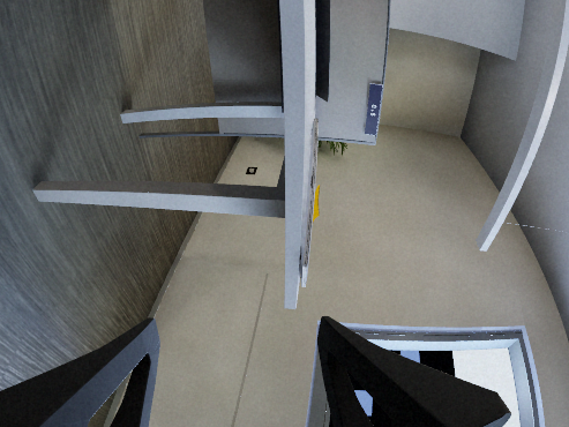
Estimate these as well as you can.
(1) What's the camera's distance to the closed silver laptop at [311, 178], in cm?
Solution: 54.5
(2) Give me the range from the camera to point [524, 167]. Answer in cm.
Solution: 115.1
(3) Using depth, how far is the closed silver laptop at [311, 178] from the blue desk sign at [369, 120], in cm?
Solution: 73.2
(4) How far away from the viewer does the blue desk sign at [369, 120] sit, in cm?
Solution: 113.2
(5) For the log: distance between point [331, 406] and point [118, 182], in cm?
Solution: 76.8
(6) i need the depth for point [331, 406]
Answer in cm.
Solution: 9.0
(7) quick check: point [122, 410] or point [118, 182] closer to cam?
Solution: point [122, 410]
